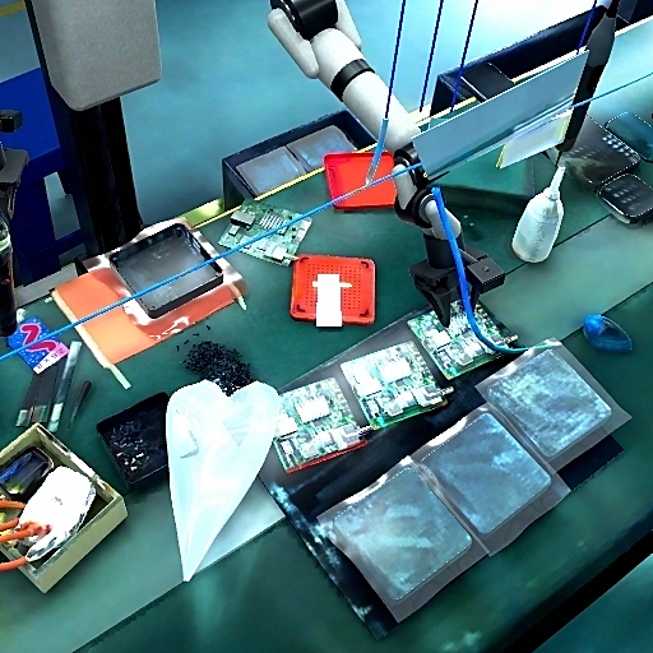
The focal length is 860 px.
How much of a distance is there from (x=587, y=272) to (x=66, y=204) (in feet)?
5.084

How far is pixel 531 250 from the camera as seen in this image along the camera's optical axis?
4.524ft

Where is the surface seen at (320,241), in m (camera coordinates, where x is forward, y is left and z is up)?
(1.397, 0.009, 0.138)

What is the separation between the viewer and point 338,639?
3.406 feet

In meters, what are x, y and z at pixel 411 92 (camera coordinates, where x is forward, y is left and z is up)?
(2.799, -0.276, 0.763)

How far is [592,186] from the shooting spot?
4.917 feet

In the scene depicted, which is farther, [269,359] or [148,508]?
[269,359]

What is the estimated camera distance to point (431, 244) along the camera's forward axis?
1226 mm

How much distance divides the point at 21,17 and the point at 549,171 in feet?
6.957

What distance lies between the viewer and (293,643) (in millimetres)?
1032

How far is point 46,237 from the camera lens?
6.710 ft

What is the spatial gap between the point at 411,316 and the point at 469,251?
13.3 cm

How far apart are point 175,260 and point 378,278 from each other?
0.320 m

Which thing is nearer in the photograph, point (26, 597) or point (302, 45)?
point (26, 597)

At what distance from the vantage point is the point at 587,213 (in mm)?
1475

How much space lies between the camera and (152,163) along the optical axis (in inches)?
99.44

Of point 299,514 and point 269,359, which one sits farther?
point 269,359
